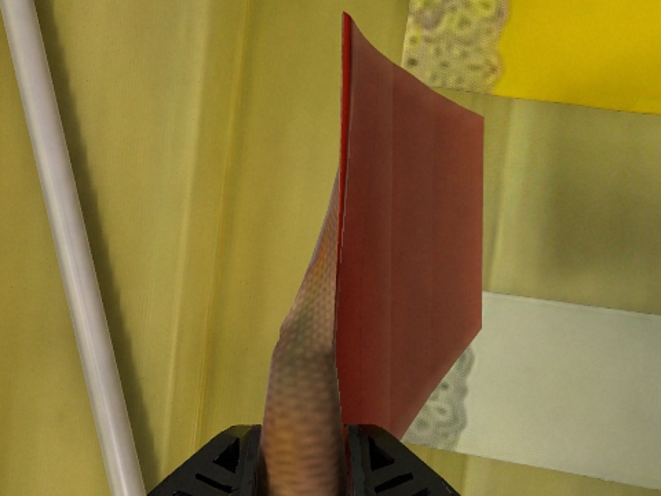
- Compare the red rectangular strip near 419,159 with the point at 522,463: which one is closer to the camera?
- the red rectangular strip near 419,159
- depth from camera for the point at 77,229
Roughly is fine.
- about 43 centimetres
- Can you tell if the point at 368,81 is more than 30 centimetres away from the camera? Return a boolean.
- false
- How far does the point at 373,478 lie from the point of view of this shot? Roughly is fine.
- about 11 centimetres
